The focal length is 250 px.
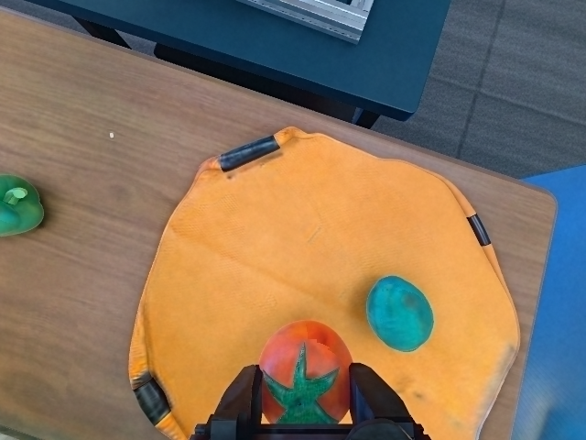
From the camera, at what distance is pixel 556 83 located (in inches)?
39.62

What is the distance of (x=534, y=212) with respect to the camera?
220 millimetres

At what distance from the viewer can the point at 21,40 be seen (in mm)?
226

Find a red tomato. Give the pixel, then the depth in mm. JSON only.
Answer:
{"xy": [292, 367], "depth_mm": 135}

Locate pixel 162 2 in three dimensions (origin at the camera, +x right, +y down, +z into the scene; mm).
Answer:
(-138, -230, 268)

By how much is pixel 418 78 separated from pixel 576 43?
4.499 feet

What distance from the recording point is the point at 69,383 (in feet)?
0.697

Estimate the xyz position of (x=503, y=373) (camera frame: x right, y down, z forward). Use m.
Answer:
(0.173, 0.126, 0.208)

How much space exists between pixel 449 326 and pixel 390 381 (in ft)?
0.221

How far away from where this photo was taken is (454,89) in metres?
1.005

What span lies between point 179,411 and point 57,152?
24.4cm

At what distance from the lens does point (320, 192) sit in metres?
0.218

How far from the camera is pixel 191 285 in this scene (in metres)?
0.214

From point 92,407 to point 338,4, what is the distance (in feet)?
1.394

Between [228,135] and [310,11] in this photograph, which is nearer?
[228,135]

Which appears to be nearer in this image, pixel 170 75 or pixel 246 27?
pixel 170 75

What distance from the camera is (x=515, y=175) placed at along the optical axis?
990mm
